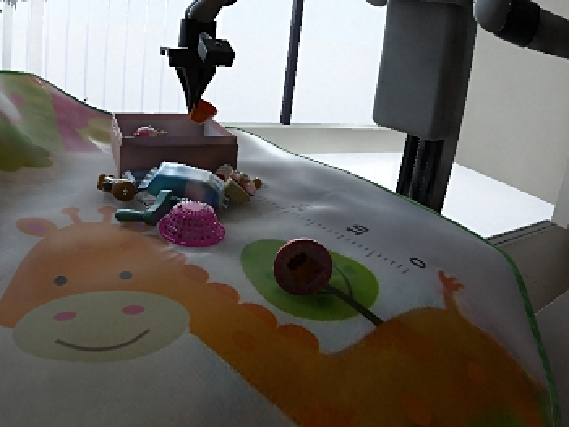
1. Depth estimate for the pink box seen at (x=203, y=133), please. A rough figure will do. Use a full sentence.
The camera is separated from the pink box seen at (x=203, y=133) by 35 inches.
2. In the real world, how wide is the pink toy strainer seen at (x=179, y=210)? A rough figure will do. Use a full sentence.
The pink toy strainer seen at (x=179, y=210) is approximately 3 inches in width.
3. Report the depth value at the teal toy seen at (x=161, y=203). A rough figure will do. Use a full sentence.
The distance between the camera and the teal toy seen at (x=161, y=203) comes out to 20 inches.
